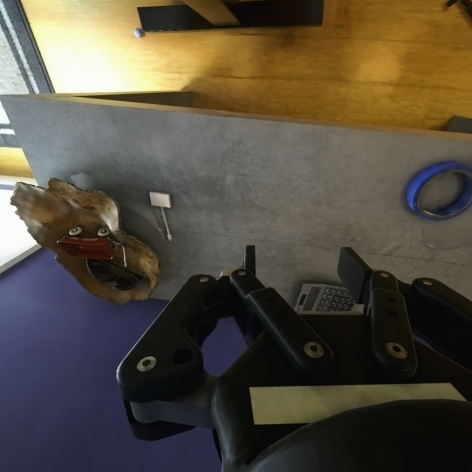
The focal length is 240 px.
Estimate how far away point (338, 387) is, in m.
0.07
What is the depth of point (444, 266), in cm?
47.3
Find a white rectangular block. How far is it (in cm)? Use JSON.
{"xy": [162, 200], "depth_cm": 45.4}
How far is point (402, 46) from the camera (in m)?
0.87
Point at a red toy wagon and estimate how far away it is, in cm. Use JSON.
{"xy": [85, 247], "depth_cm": 49.8}
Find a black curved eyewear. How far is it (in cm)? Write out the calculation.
Position in the image: (96, 269)
Opposite edges: (86, 263), (136, 286)
Size in pixels = √((136 - 86)² + (286 - 263)²) = 55 px
Physical size ≈ 12.2 cm
Depth = focal length · physical size / size in pixels = 240 · 12.2 / 55 = 53.2 cm
